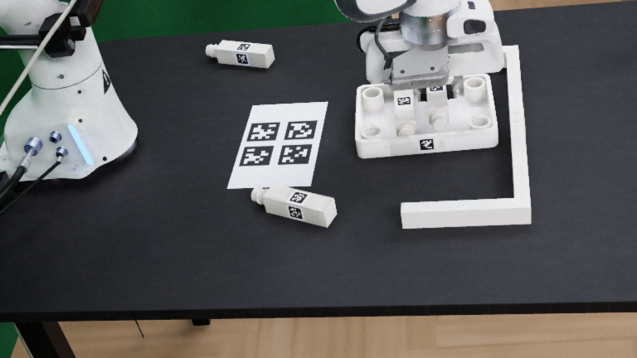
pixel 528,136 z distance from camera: 135 cm
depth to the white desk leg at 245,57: 160 cm
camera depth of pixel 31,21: 124 cm
